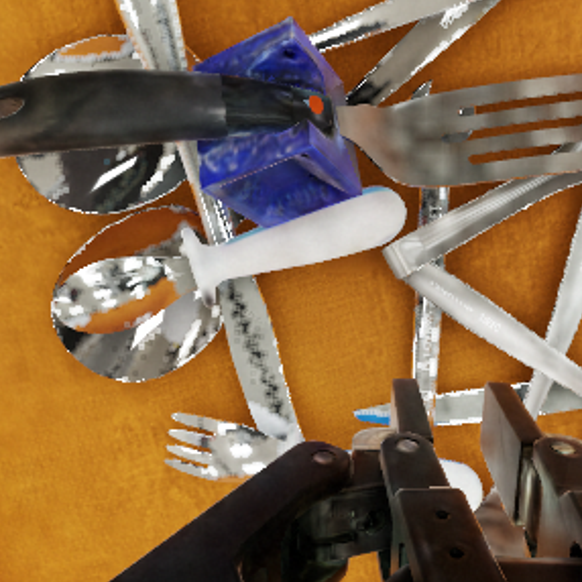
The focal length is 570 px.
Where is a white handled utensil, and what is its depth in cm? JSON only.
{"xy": [100, 302], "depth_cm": 19.7}
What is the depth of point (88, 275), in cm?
19.5
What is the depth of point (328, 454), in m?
0.12
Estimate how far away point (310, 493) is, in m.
0.11
